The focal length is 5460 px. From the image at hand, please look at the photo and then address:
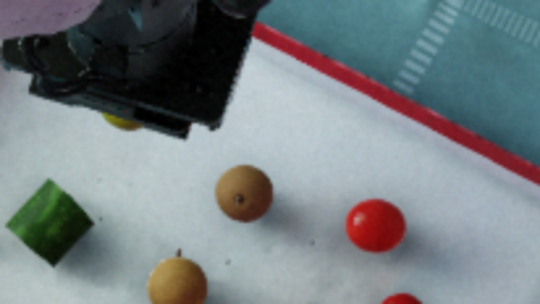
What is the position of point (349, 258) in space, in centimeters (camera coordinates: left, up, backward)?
(-3.7, -5.0, -254.7)

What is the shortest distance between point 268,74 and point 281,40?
31 mm

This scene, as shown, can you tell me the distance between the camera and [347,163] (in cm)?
256.0

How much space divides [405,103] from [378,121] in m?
0.032

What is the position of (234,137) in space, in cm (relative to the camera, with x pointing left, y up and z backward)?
(1.7, 0.7, -256.4)

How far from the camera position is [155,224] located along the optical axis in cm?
255.1

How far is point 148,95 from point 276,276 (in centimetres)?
18.6

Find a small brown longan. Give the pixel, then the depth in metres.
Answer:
(245, 192), 2.527 metres

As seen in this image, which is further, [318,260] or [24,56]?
[318,260]

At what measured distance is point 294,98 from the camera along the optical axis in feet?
8.430

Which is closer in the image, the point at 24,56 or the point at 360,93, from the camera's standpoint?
the point at 24,56

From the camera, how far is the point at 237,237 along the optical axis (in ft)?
8.364

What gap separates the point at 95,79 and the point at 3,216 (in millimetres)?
210

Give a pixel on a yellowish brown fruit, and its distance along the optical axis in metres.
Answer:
(169,292), 2.511 metres

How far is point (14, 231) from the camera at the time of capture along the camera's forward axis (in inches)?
99.27

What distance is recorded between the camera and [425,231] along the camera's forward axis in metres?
2.551

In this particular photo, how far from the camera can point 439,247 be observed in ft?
8.363

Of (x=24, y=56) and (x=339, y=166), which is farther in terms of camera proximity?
(x=339, y=166)

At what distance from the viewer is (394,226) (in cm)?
252.8
